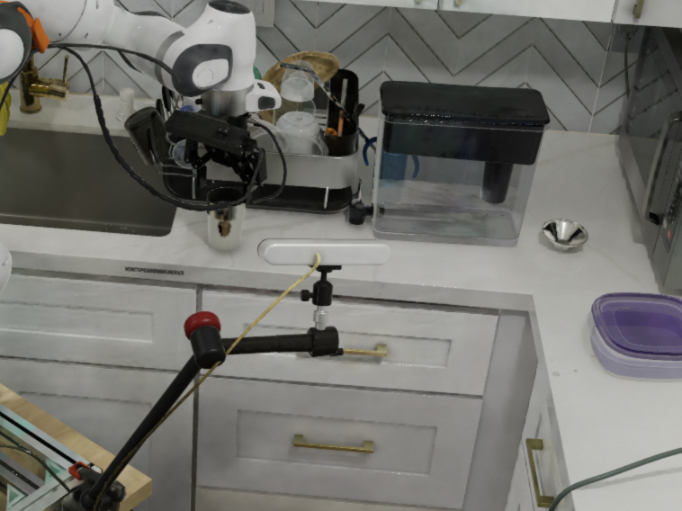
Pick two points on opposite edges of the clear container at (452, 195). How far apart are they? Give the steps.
Actual span ~ 27.5 cm
Edge pixels: (375, 163), (528, 194)
Apparent span = sqrt((528 - 375)**2 + (194 - 163)**2) = 156 px
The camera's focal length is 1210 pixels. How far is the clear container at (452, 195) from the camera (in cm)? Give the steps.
Depth = focal length * actual span / apparent span = 1210 * 27.5 / 156 = 213.3 cm
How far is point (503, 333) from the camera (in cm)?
213.2
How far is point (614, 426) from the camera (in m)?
1.78
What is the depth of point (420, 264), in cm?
212.6
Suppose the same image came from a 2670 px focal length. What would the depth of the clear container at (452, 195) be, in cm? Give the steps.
Depth = focal length * actual span / apparent span = 2670 * 27.5 / 156 = 470.7 cm
